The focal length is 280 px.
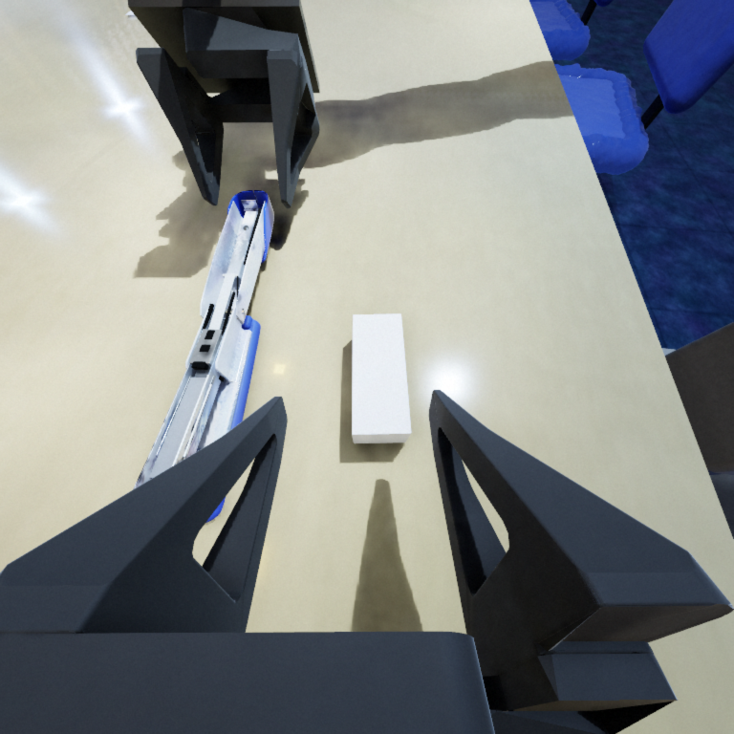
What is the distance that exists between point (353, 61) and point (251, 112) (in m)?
0.297

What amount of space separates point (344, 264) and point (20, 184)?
0.342 meters

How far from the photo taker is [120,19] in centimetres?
47.5

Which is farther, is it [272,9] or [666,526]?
[272,9]

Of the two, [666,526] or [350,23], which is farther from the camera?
[350,23]

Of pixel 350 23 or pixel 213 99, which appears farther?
pixel 350 23

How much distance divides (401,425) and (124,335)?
0.671ft

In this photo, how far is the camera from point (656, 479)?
154mm

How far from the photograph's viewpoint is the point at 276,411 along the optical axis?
10.4cm

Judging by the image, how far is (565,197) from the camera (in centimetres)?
26.1

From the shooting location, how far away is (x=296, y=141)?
22.2 centimetres

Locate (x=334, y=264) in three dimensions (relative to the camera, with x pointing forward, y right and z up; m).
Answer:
(0.226, -0.027, 0.083)

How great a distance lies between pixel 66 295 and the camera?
214mm

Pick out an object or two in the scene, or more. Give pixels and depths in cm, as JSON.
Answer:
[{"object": "white box", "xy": [375, 361], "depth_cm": 15.9}]

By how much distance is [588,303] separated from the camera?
0.680 ft

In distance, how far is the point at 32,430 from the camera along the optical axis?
0.169m

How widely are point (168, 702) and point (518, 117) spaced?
1.586 feet

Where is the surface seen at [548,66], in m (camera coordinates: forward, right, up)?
(0.382, 0.248, 0.412)
